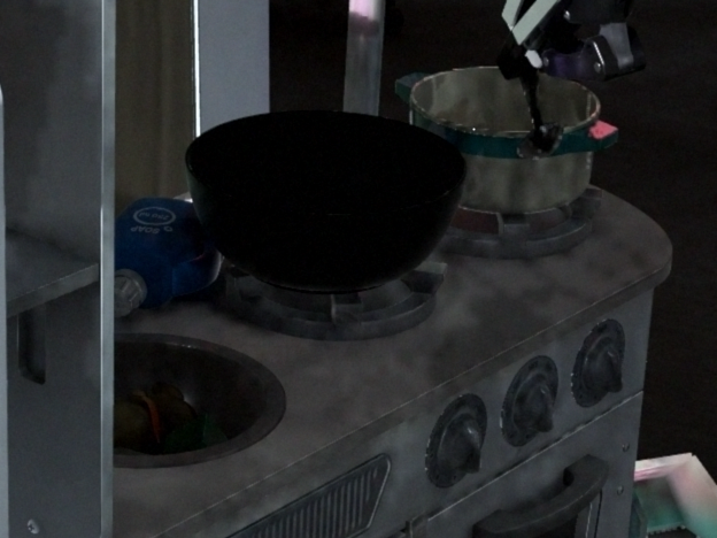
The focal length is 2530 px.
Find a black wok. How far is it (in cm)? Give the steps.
Pixel: (418, 184)
Opposite edges: (193, 202), (459, 202)
Apparent span = 459 - 193 = 266 px
Actual span ≈ 15.8 cm
Depth = focal length · actual span / apparent span = 2530 · 15.8 / 266 = 150.3 cm
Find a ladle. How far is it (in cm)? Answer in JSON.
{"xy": [540, 141], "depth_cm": 146.7}
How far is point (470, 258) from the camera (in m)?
1.635
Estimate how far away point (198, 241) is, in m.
1.573
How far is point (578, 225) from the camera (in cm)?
165.7
